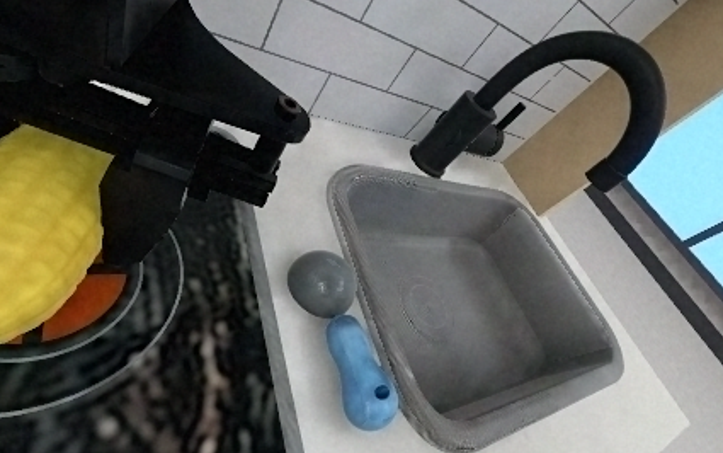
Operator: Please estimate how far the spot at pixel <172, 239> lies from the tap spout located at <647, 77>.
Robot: 26.2 centimetres
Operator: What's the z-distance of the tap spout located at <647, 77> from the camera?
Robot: 21.2 centimetres
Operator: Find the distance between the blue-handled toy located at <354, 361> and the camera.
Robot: 15.0 centimetres
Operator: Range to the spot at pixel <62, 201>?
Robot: 7.9 centimetres
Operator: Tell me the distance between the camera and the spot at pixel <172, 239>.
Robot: 14.8 centimetres
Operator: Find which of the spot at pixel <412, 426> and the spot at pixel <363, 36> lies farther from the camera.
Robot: the spot at pixel <363, 36>
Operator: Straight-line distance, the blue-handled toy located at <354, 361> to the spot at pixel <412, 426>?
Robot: 4.4 centimetres
